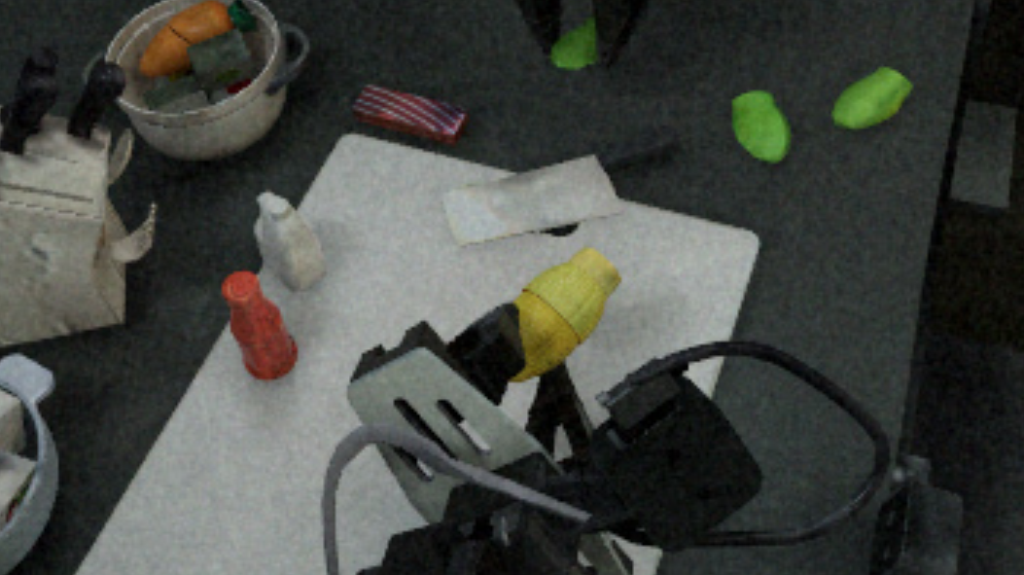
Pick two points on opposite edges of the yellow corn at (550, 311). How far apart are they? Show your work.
Actual span: about 3.8 cm
Edges: (528, 286), (579, 344)
Apparent span = sqrt((579 - 528)^2 + (344 - 286)^2) = 77 px
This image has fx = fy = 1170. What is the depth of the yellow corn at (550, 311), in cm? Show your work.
Depth = focal length * actual span / apparent span = 1170 * 3.8 / 77 = 57.7 cm
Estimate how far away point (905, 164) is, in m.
0.718
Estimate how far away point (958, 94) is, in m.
0.750
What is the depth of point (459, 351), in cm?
53.1
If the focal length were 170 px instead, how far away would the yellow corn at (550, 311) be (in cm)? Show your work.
Depth = focal length * actual span / apparent span = 170 * 3.8 / 77 = 8.4 cm
